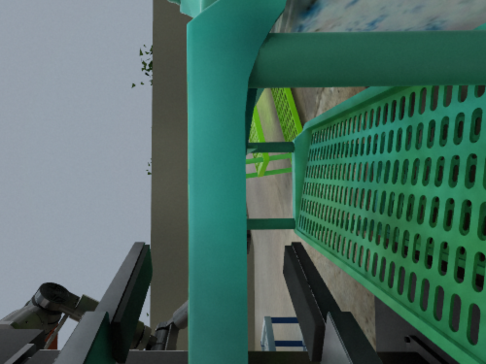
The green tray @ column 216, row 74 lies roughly 7.7 cm from the fingertips.
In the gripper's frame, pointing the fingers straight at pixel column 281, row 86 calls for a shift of 2.8 cm right and 7.0 cm up.
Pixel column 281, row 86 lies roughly 8.0 cm from the fingertips.
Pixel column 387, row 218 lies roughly 26.5 cm from the fingertips.
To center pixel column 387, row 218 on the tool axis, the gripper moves 18.1 cm right and 7.6 cm down.
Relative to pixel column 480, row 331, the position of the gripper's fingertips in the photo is higher.
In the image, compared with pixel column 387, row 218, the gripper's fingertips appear lower.
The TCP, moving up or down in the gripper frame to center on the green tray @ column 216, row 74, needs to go 7.6 cm up.
